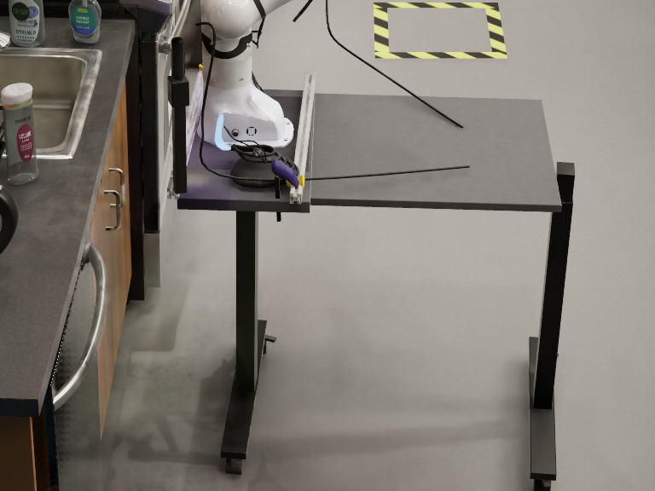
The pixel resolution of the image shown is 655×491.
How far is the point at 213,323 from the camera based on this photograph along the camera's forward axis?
16.720 feet

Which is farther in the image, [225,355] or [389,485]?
[225,355]

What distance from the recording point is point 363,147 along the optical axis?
4371 mm

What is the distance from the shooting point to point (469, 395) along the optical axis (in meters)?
4.838

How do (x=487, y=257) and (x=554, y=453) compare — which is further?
(x=487, y=257)

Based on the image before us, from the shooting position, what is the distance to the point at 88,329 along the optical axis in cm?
389.9

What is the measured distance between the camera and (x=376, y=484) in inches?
177.61

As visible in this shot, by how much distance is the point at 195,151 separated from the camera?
4274mm

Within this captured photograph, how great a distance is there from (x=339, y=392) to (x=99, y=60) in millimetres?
1059

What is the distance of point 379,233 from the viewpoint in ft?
18.137

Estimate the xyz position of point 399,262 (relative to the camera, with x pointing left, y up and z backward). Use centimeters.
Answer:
(-20.6, -4.8, -539.4)

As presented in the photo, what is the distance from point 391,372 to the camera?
4919mm

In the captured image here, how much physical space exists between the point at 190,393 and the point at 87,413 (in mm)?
915

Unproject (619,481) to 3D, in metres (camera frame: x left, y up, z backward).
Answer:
(-0.704, -0.568, -4.546)

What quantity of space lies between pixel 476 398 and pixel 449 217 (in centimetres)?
92.5

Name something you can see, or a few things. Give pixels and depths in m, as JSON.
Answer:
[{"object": "shampoo bottle", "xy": [15, 158], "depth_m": 3.923}, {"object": "clear hand soap bottle", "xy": [85, 25], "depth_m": 4.536}]

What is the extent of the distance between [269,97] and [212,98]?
0.148 metres

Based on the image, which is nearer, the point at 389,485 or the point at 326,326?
the point at 389,485
